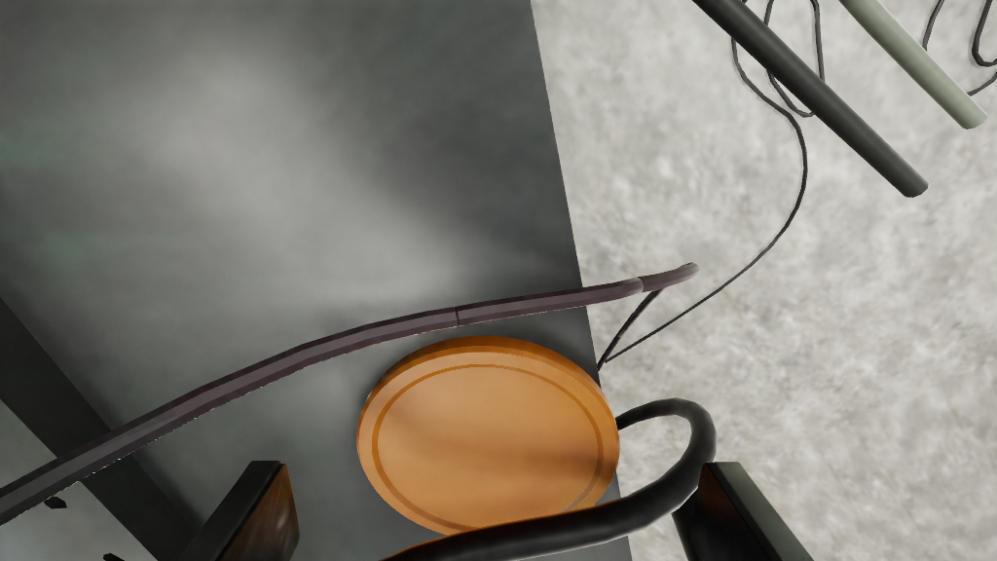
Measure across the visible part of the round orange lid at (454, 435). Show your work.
True size ≈ 6.6 cm
Edge pixels: (358, 455), (609, 405)
Size in the image = √((609 - 358)² + (455 - 405)²) = 256 px
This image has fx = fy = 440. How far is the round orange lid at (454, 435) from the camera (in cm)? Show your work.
Depth = focal length · true size / size in the image = 440 · 6.6 / 256 = 11.3 cm
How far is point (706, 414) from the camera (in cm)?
15.9
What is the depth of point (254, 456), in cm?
12.6
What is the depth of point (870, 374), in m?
1.162
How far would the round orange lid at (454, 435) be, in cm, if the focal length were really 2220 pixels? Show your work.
Depth = focal length · true size / size in the image = 2220 · 6.6 / 256 = 57.2 cm
